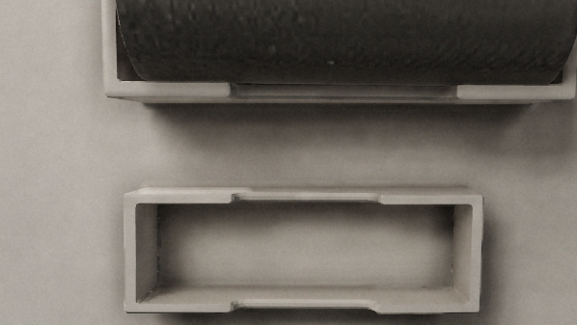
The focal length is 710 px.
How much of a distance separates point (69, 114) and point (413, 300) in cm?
6.4

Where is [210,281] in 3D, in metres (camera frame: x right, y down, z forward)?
(-0.013, 0.020, 0.121)

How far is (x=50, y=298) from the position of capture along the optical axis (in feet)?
0.400

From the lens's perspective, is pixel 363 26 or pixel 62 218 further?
pixel 62 218

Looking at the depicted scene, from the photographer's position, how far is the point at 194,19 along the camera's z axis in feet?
0.295

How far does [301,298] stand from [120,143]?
4.0 cm

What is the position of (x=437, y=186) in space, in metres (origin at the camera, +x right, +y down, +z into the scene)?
(0.025, 0.004, 0.118)

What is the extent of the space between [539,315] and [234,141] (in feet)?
0.196

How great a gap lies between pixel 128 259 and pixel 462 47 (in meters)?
0.057

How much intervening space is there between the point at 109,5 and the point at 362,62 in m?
0.035

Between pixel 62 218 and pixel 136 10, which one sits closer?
pixel 136 10

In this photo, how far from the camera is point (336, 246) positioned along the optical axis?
0.119m

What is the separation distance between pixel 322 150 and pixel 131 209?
0.107 feet

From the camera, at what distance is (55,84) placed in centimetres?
12.1

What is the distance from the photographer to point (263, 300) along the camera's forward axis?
4.36 inches

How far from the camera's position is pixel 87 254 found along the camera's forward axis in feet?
0.399

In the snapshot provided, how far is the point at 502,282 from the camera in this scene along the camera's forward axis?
0.118 metres

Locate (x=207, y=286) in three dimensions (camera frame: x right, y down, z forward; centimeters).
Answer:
(-1.3, 2.1, 12.0)

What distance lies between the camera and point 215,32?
0.298 feet

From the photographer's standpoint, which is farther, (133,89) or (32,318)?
(32,318)

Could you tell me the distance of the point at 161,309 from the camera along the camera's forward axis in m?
0.108
